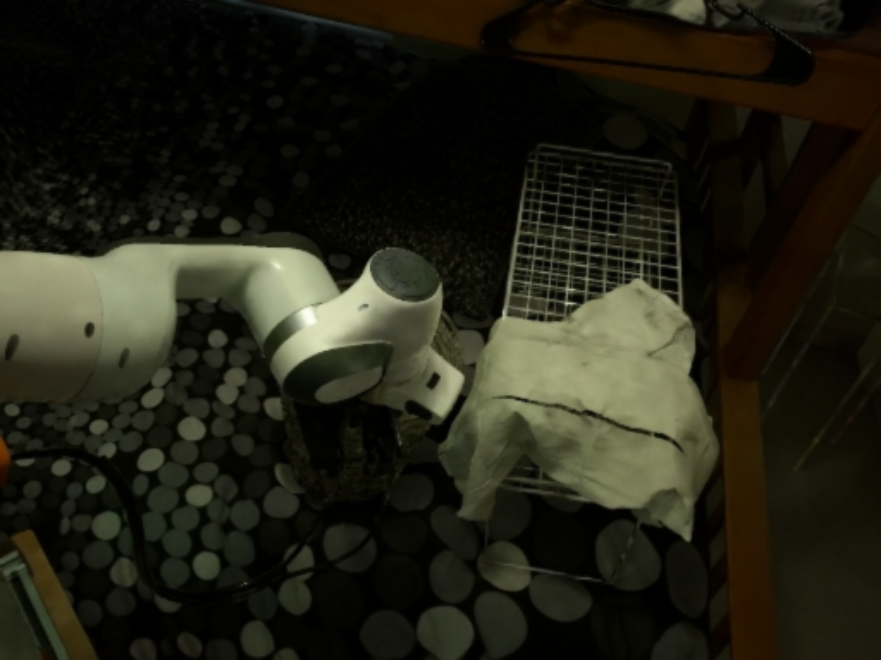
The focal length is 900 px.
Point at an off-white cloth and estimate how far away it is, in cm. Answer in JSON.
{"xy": [653, 341], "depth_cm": 123.0}
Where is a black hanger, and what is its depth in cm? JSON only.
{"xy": [794, 55], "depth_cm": 93.1}
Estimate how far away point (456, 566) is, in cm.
136.8
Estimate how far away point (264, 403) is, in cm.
152.2
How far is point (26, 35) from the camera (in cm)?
209.2
